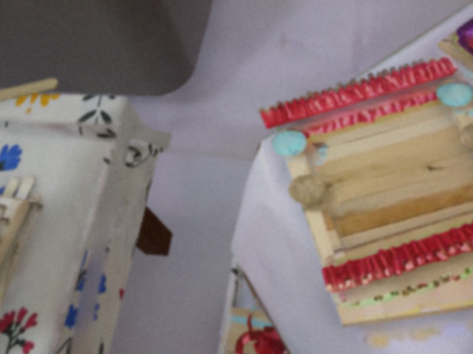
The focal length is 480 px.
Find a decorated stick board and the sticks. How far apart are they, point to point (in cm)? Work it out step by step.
Decorated stick board: at (441, 191), depth ≈ 27.3 cm
Sticks: at (33, 201), depth ≈ 38.5 cm
Difference in the image plane ≈ 29.3 cm
Depth difference = 38.5 − 27.3 = 11.2 cm
Total distance = √(difference in the image plane² + depth difference²) = √(29.3² + 11.2²) = 31.4 cm
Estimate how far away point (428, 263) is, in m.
0.25
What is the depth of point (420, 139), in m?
0.29
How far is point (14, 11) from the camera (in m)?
0.51
